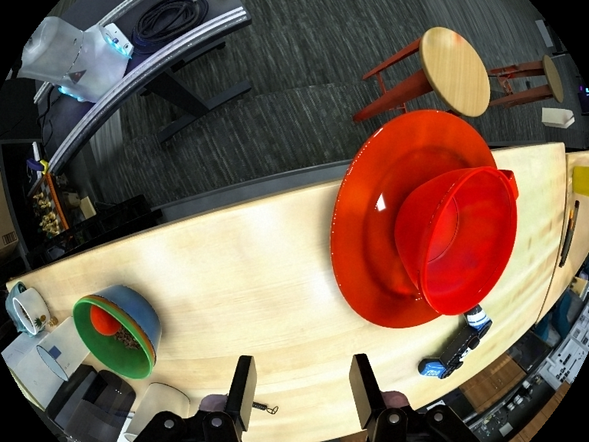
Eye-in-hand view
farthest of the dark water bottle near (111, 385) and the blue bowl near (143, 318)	the dark water bottle
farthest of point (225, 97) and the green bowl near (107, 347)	point (225, 97)
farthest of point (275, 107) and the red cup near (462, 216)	point (275, 107)
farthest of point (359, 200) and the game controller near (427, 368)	the game controller near (427, 368)
